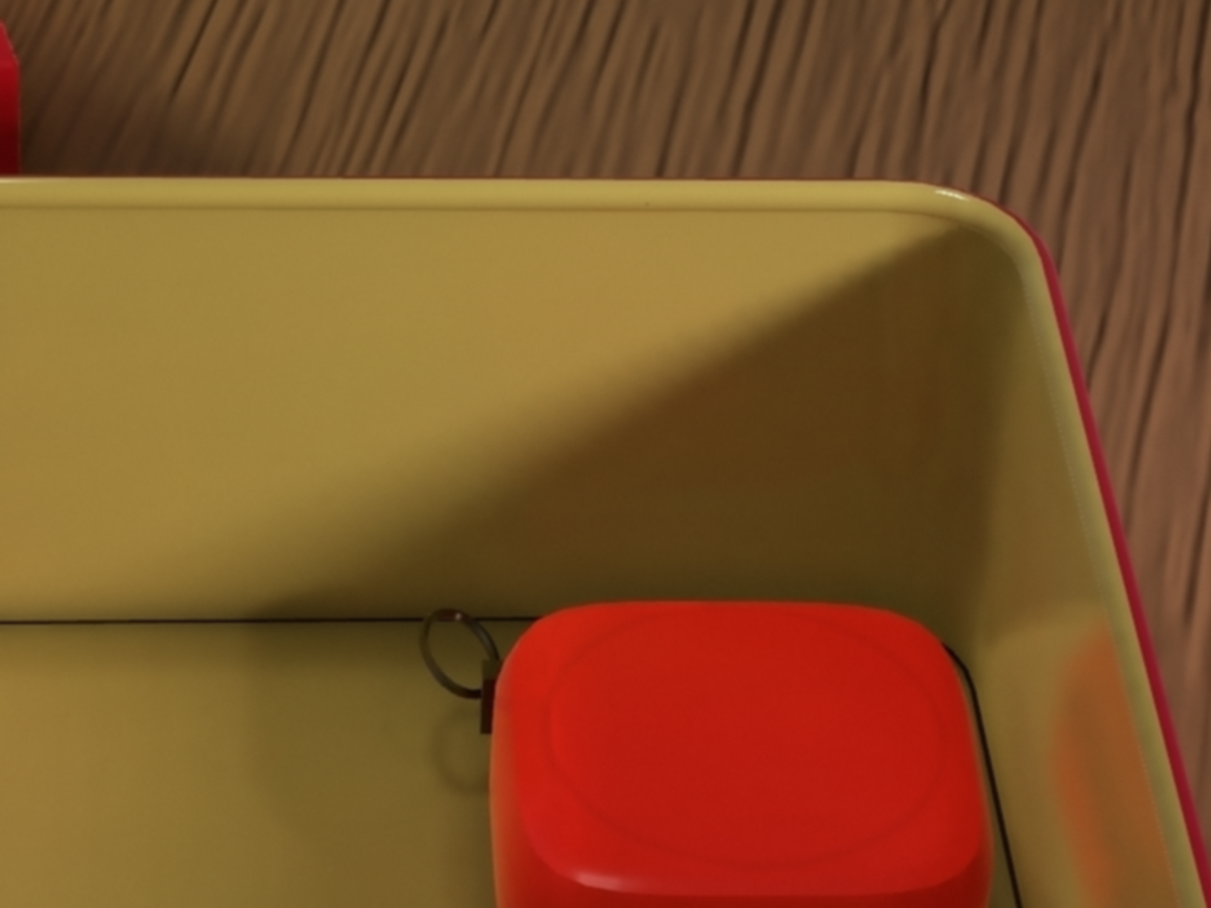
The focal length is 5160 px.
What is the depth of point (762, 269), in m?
0.509
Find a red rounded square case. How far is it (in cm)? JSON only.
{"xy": [801, 847], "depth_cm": 47.8}
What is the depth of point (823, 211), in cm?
50.5
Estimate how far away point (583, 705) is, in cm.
49.2
